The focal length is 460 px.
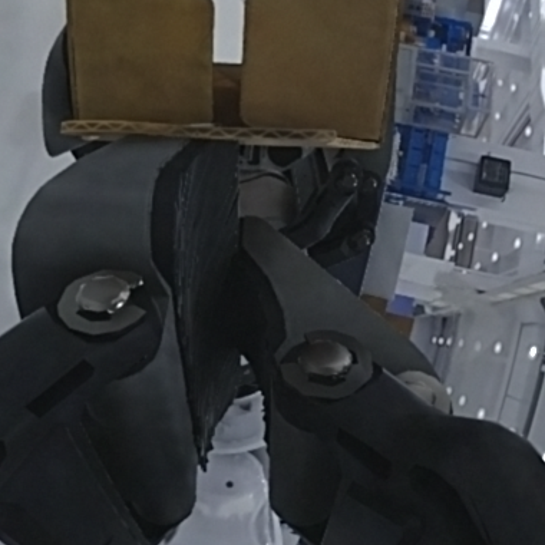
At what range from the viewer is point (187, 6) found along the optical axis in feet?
0.299

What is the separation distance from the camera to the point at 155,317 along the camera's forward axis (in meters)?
0.042

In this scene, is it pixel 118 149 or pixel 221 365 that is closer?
pixel 118 149

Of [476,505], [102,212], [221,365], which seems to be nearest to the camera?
[476,505]

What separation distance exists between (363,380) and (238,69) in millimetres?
153

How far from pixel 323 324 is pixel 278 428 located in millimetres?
17

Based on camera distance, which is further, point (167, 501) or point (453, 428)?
point (167, 501)

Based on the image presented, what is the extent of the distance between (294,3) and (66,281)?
0.081m

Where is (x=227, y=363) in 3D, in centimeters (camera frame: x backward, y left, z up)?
(-8.4, 0.8, -1.7)

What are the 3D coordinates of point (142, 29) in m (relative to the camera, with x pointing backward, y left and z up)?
(-0.094, 0.031, 0.056)

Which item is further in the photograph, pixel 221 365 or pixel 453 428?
pixel 221 365

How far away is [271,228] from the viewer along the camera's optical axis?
7.8 cm

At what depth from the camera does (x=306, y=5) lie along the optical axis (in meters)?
0.092

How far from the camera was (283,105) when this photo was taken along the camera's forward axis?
109mm

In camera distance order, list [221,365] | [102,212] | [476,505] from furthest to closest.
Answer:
[221,365], [102,212], [476,505]

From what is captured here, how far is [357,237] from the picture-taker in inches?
6.56

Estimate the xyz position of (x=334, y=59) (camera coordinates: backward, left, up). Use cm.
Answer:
(-10.0, -1.5, 5.0)

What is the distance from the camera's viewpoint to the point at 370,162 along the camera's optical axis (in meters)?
0.149

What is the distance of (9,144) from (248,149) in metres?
0.170

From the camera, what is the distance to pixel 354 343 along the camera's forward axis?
0.153ft

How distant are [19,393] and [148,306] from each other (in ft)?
0.048

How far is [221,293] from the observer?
0.238 feet

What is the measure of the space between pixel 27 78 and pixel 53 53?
7.98 inches
